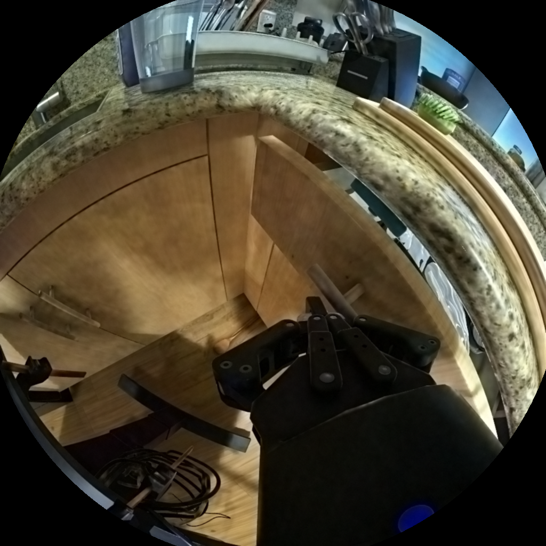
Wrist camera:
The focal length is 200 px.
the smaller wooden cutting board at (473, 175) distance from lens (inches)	3.8
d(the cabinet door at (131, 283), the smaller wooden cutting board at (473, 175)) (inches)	22.4
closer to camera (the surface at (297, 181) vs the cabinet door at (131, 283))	surface at (297, 181)
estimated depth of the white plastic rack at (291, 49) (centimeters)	23.3
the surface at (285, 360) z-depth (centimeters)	11.6
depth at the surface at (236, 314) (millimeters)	894
